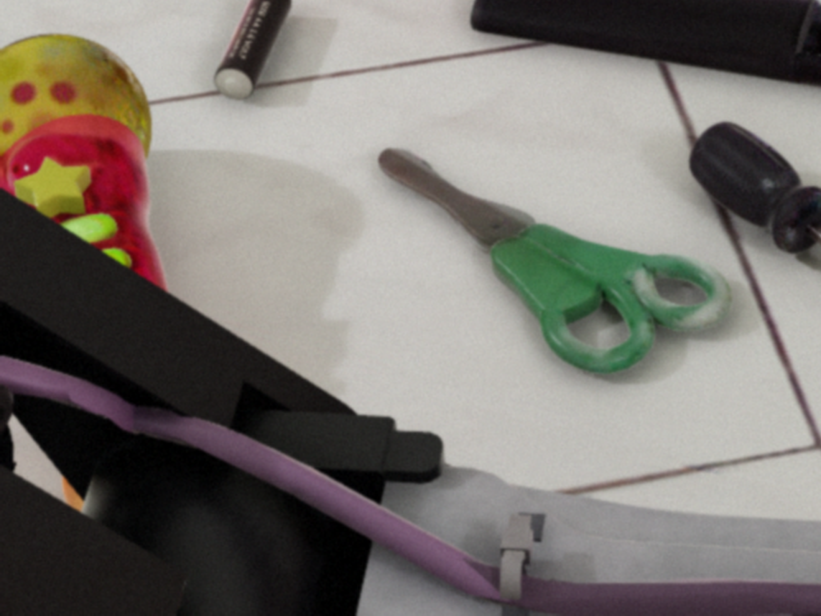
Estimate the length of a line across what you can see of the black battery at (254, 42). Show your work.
Physical size ≈ 1.4 cm
Edges: (233, 32), (272, 50)
Apparent size = √((272 − 233)² + (50 − 32)²) = 43 px
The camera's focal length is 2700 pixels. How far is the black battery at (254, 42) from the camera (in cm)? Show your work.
Distance = focal length × physical size / apparent size = 2700 × 1.4 / 43 = 87.9 cm
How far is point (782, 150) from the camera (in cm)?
87.1
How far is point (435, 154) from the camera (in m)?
0.875
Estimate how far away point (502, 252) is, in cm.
82.6
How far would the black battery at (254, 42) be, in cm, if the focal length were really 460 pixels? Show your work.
Distance = focal length × physical size / apparent size = 460 × 1.4 / 43 = 15.0 cm
